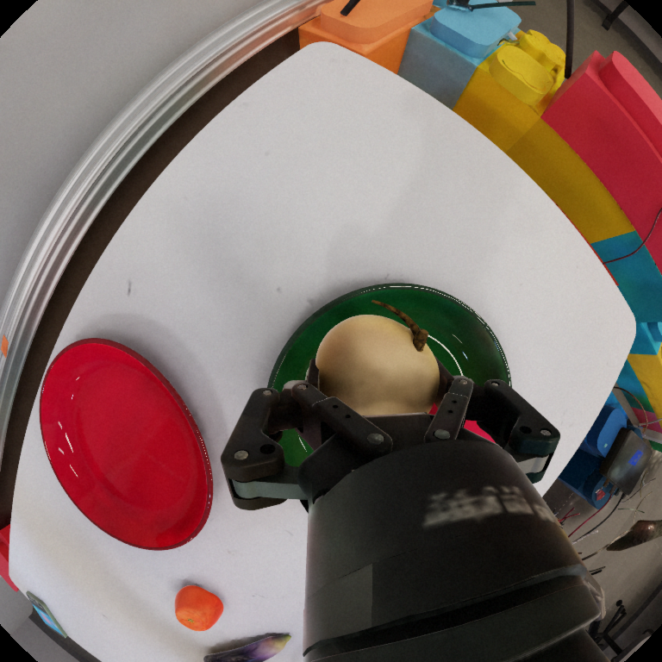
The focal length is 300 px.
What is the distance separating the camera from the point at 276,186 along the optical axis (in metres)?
0.273

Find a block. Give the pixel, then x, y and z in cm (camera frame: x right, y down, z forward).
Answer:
(540, 145), at (42.1, -37.2, 42.8)

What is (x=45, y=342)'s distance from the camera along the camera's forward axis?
17.43 inches

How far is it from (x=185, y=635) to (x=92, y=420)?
405 mm

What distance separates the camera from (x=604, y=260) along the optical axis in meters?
0.520

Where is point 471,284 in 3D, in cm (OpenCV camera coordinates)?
(13.8, -4.5, 27.6)

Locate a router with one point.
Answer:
(619, 463)

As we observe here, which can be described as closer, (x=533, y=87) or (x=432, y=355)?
(x=432, y=355)

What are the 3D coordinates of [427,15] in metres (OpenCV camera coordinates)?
(0.202, -0.658, 0.364)

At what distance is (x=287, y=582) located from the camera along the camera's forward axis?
0.280 meters

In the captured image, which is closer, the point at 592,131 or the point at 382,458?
the point at 382,458

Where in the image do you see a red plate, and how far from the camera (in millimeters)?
(164, 467), 273 millimeters

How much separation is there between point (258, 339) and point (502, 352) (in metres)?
0.225

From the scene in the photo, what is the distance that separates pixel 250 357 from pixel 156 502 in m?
0.217

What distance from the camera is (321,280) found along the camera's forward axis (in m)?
0.275

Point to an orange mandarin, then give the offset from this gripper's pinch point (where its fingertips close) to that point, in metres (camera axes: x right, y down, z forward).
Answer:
(196, 611), offset (-0.195, 0.323, 0.029)

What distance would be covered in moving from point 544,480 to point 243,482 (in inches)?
14.63

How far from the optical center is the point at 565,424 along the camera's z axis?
0.280 metres

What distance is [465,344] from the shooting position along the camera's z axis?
269 millimetres

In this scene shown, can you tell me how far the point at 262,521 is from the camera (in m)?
0.278

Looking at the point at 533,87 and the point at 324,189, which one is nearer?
the point at 324,189
